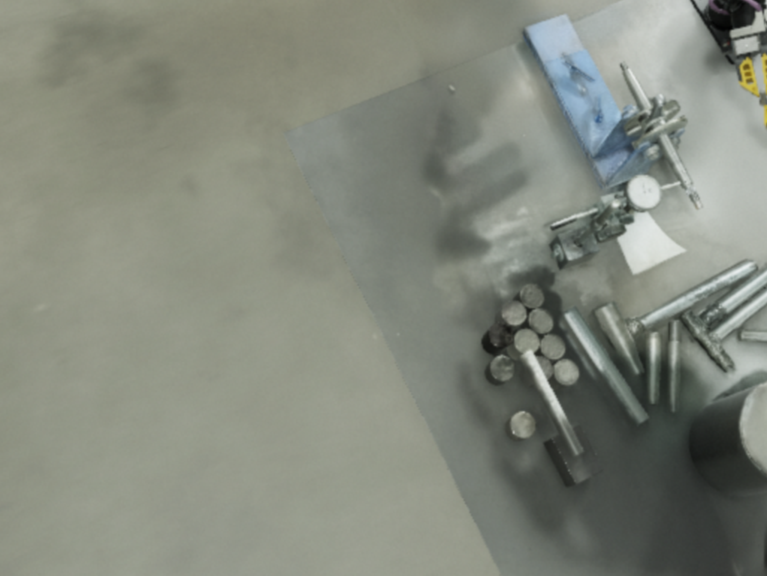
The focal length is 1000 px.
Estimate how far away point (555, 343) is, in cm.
163.7
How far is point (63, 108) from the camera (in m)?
1.709
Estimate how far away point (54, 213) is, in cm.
164.6
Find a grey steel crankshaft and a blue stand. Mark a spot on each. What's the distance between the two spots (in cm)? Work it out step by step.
Grey steel crankshaft: at (660, 124), depth ~ 159.0 cm
Blue stand: at (577, 80), depth ~ 183.0 cm
Gap in the image plane ~ 14.0 cm
Depth gap = 183.0 - 159.0 = 24.0 cm
Total distance = sqrt(gap in the image plane**2 + depth gap**2) = sqrt(14.0**2 + 24.0**2) = 27.8 cm
